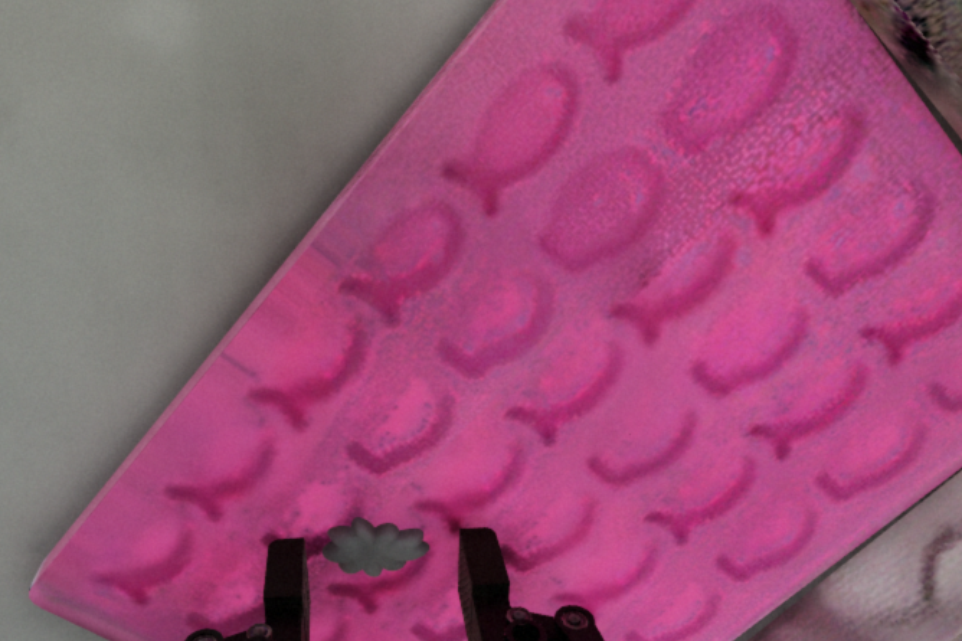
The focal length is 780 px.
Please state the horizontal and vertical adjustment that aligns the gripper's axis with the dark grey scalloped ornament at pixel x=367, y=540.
Left 0.3 cm; up 0.5 cm.
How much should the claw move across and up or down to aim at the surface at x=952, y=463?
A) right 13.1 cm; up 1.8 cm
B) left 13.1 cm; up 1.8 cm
A) right 13.1 cm; up 1.8 cm
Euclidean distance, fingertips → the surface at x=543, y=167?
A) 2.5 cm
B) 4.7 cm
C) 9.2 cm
C) 9.2 cm
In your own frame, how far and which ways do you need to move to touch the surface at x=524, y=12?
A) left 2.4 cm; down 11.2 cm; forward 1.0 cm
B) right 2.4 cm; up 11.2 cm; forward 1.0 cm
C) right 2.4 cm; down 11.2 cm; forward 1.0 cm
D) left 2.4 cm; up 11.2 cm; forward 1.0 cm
B) right 2.4 cm; up 11.2 cm; forward 1.0 cm
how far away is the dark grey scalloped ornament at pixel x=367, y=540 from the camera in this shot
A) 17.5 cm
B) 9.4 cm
A) 17.5 cm
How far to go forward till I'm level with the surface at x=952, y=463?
1.0 cm.
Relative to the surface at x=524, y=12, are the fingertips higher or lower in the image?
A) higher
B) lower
B) lower
